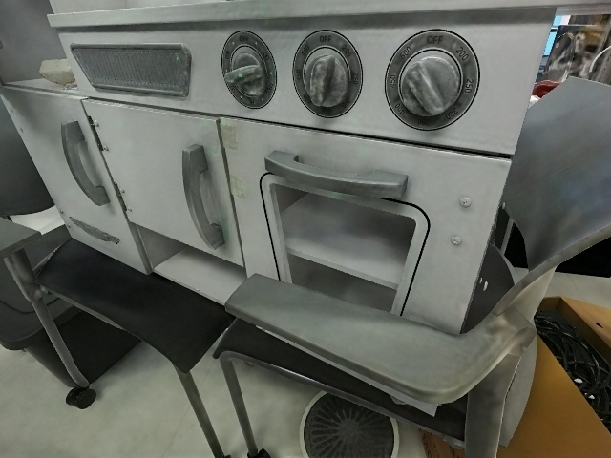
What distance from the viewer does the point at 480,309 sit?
21.77 inches

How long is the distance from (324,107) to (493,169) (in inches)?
5.08

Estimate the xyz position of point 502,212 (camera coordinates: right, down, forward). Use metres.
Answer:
(0.838, -0.071, 1.335)

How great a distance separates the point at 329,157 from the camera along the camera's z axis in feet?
0.884

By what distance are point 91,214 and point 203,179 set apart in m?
0.342

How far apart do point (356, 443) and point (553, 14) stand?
35.11 inches

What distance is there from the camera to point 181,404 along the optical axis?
904 millimetres

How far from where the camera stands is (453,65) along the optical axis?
19.0 centimetres

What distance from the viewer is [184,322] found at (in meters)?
0.549

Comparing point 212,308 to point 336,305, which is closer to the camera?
point 336,305

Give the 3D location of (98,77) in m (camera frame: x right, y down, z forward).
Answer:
(-0.236, -0.174, 0.388)

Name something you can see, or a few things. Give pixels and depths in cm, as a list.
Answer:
- cabinet door (70,176): 56.3 cm
- oven knob (438,92): 19.1 cm

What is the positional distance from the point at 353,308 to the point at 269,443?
691 millimetres

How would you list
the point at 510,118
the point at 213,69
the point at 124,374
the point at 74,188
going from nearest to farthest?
1. the point at 510,118
2. the point at 213,69
3. the point at 74,188
4. the point at 124,374

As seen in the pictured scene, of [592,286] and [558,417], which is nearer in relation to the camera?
[558,417]

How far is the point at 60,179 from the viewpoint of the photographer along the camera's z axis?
1.946 ft

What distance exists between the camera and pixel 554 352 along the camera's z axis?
0.635 metres

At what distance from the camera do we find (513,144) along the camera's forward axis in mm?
192
